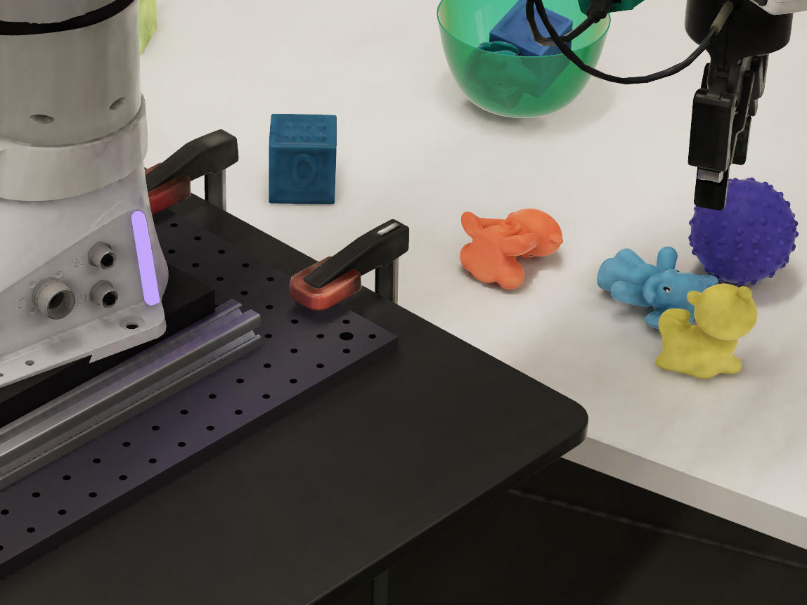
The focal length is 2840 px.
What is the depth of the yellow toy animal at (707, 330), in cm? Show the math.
Real size ≈ 7.1 cm
Opposite edges: (658, 326), (747, 334)
Size in the image = √((747 - 658)² + (334 - 326)²) = 89 px
Depth = focal length · real size / size in the image = 2840 · 7.1 / 89 = 226.6 cm
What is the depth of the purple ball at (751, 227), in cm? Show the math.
Real size ≈ 8.2 cm
Opposite edges: (703, 266), (785, 200)
Size in the image = √((785 - 703)² + (266 - 200)²) = 105 px
Depth = focal length · real size / size in the image = 2840 · 8.2 / 105 = 221.8 cm
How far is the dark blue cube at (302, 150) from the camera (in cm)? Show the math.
Real size ≈ 7.6 cm
Opposite edges: (301, 203), (303, 114)
Size in the image = √((303 - 301)² + (203 - 114)²) = 89 px
Depth = focal length · real size / size in the image = 2840 · 7.6 / 89 = 242.5 cm
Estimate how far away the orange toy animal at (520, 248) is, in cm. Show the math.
Real size ≈ 8.0 cm
Opposite edges: (460, 252), (560, 246)
Size in the image = √((560 - 460)² + (252 - 246)²) = 100 px
Depth = focal length · real size / size in the image = 2840 · 8.0 / 100 = 227.2 cm
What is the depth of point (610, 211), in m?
2.34
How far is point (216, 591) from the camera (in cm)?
174.3
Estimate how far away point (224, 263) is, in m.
2.04
